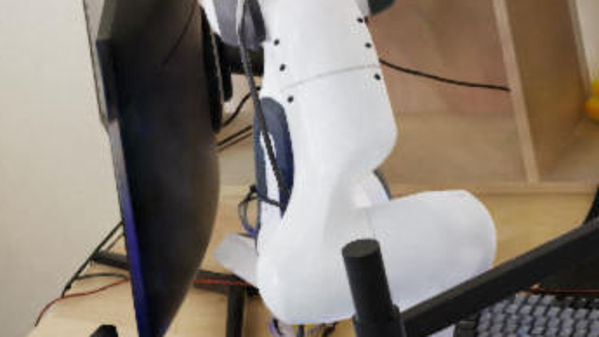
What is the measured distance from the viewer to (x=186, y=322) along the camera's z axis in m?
3.683

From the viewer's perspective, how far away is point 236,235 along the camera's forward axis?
3442 millimetres

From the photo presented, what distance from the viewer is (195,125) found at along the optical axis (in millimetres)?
3442

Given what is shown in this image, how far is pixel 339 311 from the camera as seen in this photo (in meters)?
2.881

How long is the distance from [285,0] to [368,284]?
0.675 meters

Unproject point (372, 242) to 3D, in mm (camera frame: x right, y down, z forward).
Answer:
(61, 62, 2310)

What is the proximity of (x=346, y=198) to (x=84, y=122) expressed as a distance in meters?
1.591

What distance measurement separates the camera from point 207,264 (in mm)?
3827

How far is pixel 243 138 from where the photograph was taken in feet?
13.593

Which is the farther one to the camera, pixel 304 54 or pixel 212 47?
pixel 212 47

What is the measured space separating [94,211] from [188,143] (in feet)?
3.614

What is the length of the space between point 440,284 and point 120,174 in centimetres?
53.4

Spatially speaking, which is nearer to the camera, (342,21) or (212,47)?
(342,21)

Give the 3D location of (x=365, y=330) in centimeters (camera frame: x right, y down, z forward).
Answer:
(5.6, 13.7, 231.7)

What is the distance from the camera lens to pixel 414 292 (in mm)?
2878

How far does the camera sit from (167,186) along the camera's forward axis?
3.342 meters

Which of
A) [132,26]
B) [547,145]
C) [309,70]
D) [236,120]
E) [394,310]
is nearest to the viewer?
[394,310]
